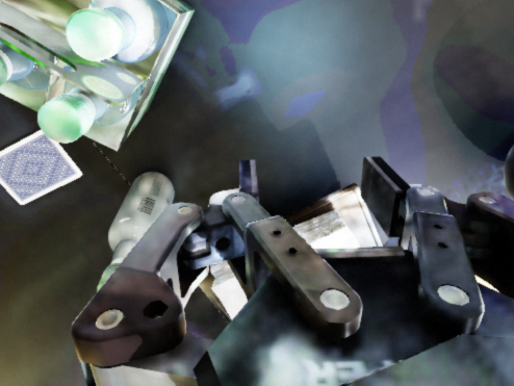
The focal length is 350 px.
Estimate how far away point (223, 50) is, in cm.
34.6
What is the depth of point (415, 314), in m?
0.078
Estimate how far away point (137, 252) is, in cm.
9.9
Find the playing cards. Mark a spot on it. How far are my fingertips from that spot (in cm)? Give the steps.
Where the fingertips would meet: at (307, 174), depth ≈ 17.4 cm
Playing cards: at (32, 176), depth ≈ 39.4 cm
Forward = object depth − fingertip depth = 39.4 − 17.4 = 22.0 cm
Right of the fingertips ≈ -27.0 cm
Down from the fingertips ≈ 0.0 cm
Straight-line distance = √(forward² + right² + down²) = √(22.0² + (-27.0)² + 0.0²) = 34.8 cm
